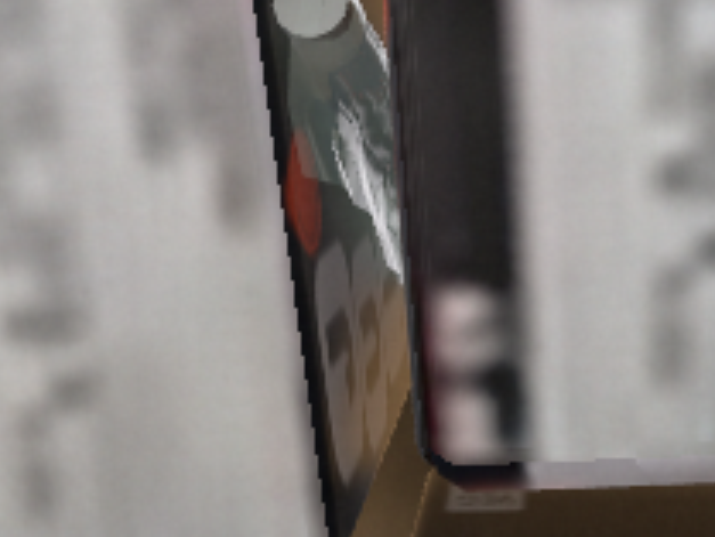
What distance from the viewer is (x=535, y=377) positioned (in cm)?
8.3

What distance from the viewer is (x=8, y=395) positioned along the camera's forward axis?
0.087 metres

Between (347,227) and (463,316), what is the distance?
0.68 inches

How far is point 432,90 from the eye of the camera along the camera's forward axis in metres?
0.081

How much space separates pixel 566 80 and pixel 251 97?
17 millimetres

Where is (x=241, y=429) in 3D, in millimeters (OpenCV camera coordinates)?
(-6, 9, 86)

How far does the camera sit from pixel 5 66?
8.3 cm

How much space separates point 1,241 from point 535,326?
0.029 m

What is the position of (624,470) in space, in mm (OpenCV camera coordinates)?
(15, 11, 84)

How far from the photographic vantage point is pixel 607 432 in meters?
0.083

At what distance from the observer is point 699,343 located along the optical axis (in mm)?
81

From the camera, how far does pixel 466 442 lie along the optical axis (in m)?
0.084

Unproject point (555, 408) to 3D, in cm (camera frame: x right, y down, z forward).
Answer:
(1.1, 0.8, 8.3)

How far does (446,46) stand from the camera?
0.080 meters

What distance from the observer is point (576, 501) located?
0.129 metres

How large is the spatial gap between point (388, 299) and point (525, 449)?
3.1cm
